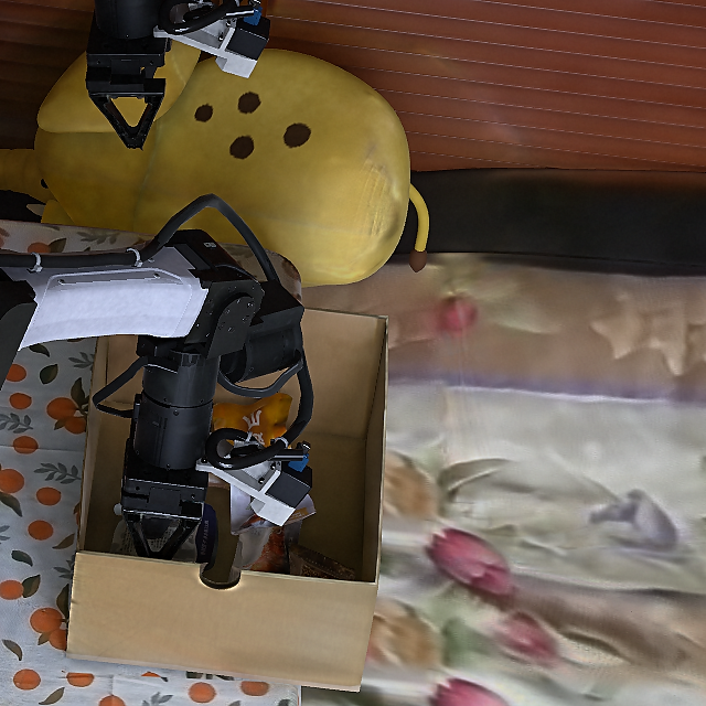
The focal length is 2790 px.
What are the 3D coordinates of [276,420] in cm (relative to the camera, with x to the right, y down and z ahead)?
(-6.6, 5.8, 239.7)

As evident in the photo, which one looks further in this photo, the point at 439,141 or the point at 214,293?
the point at 439,141

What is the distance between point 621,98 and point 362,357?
0.72m

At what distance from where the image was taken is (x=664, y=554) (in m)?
2.78

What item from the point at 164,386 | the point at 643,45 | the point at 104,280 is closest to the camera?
the point at 104,280

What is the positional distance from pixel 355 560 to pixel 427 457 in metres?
0.49

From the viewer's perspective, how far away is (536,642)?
268.3 centimetres

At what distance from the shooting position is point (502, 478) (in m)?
2.82

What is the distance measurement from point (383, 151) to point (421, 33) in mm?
230

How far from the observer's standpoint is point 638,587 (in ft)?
9.01

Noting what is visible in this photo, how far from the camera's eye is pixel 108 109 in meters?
2.30

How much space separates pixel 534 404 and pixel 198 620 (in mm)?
766

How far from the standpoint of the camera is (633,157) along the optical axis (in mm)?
3058

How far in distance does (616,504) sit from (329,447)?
1.572 feet

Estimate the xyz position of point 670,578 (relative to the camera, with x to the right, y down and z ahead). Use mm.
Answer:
(313, 223, 2758)

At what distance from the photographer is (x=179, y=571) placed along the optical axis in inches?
84.66

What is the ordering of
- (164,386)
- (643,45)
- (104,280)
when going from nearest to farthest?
(104,280) → (164,386) → (643,45)

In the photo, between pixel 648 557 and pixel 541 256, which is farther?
pixel 541 256

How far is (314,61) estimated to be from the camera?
2831mm

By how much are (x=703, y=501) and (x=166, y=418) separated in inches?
33.76

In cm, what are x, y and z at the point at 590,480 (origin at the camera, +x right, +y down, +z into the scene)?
(24.1, 12.9, 282.9)

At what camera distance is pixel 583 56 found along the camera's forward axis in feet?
9.75

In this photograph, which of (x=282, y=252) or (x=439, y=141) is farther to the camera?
(x=439, y=141)
